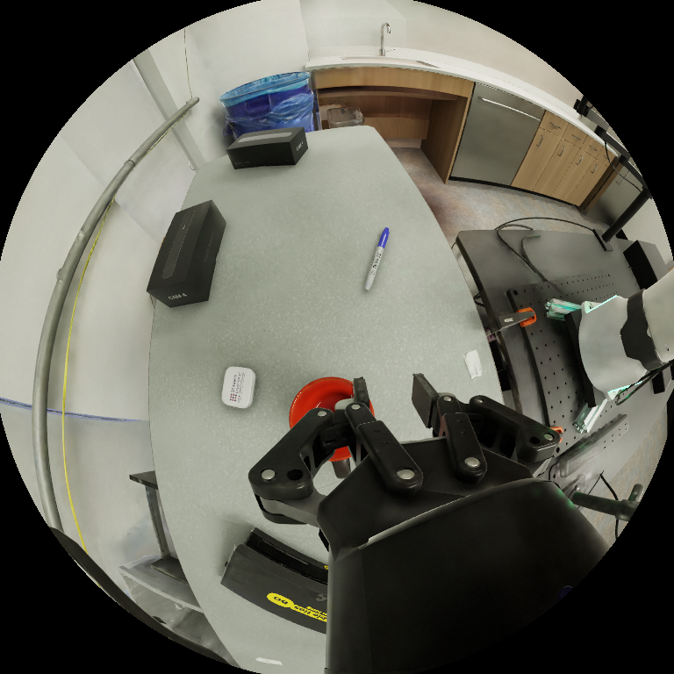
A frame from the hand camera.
left/right distance from the fingertips to the small white tin seen at [237, 382]
No need to be exact.
=> 19 centimeters to the left.
so is pixel [484, 255] left of the tool tip or what
=> No.
With respect to the gripper, is pixel [346, 243] located on the left or on the right?
=> Left.
How much do I need to move up or down, in my own frame, to center the gripper on pixel [377, 412]? No need to be exact.
=> 10 centimeters down.
Along the approach vector, what's the offset from the TCP to the small white tin seen at [237, 382]? No need to be exact.
=> 14 centimeters.
